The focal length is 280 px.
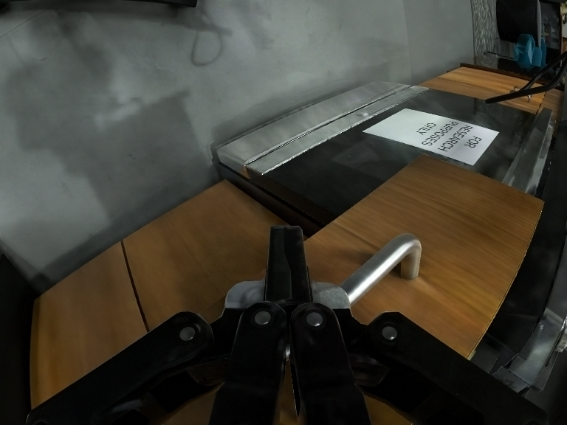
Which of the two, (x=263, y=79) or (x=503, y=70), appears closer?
(x=263, y=79)

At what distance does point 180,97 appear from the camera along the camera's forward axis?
722 millimetres

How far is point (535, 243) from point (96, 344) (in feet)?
2.459

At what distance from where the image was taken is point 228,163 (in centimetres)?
75.1

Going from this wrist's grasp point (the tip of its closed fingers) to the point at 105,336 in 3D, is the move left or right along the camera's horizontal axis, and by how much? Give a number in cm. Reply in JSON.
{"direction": "left", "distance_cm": 34.1}

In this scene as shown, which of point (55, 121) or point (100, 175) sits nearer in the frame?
point (55, 121)

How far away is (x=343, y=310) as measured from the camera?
0.074 meters

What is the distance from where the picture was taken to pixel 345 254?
0.158m

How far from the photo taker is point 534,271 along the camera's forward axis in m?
0.240

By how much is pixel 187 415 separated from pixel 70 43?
0.808 metres

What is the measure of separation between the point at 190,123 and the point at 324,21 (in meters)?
0.631

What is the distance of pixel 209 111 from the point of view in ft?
2.604

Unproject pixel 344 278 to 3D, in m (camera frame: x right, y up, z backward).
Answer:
(0.032, -0.035, -0.144)

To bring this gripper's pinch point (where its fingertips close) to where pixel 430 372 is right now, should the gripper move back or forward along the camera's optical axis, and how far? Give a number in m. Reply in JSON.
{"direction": "back", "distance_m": 0.060}

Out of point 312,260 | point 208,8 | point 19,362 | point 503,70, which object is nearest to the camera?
point 312,260

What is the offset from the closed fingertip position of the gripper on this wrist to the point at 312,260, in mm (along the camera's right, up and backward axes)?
(16, -15, -49)

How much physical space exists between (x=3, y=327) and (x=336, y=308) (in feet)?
2.461

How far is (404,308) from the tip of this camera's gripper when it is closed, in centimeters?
6.7

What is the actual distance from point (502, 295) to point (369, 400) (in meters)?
0.084

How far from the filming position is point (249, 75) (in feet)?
2.685

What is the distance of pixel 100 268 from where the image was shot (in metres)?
0.596

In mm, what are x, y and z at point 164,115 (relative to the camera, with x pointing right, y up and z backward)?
(-339, 276, -717)

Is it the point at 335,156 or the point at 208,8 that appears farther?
the point at 208,8

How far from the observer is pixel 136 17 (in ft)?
1.787

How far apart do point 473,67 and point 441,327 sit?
1.952 m

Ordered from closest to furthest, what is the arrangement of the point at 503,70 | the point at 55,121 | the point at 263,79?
the point at 55,121
the point at 263,79
the point at 503,70

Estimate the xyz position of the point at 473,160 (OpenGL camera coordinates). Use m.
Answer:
(0.378, 0.104, -0.464)
